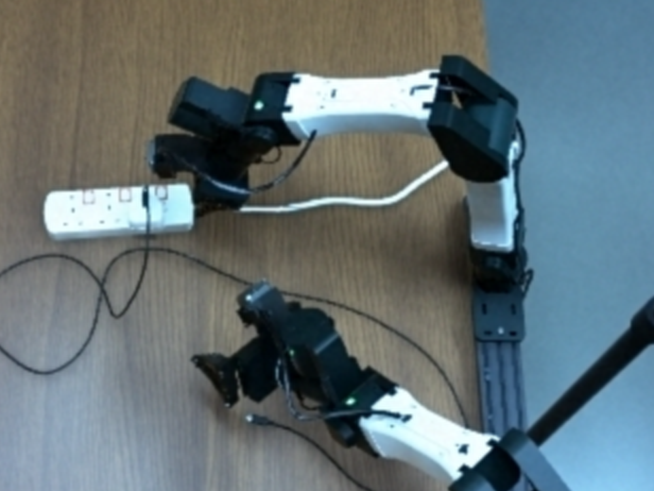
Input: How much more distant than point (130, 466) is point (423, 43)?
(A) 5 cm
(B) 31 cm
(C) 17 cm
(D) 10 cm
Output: B
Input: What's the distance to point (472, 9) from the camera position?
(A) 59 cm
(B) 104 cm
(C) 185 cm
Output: C
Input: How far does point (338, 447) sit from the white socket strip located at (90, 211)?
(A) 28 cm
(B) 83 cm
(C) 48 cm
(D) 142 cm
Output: C
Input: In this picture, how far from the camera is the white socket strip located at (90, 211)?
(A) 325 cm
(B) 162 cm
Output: B
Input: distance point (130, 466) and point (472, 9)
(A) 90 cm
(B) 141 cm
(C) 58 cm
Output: A
